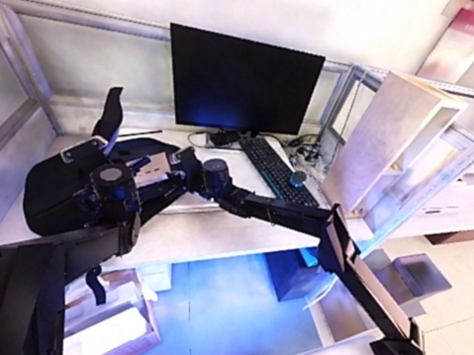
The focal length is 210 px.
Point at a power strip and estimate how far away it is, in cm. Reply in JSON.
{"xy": [318, 166], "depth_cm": 100.9}
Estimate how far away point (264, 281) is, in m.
1.401
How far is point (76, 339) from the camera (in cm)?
63.2
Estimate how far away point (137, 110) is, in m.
0.863
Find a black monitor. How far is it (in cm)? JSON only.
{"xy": [266, 88], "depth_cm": 82.3}
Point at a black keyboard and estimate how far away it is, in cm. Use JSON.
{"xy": [263, 151], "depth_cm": 94.8}
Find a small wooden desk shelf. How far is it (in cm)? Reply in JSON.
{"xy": [401, 138], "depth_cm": 62.4}
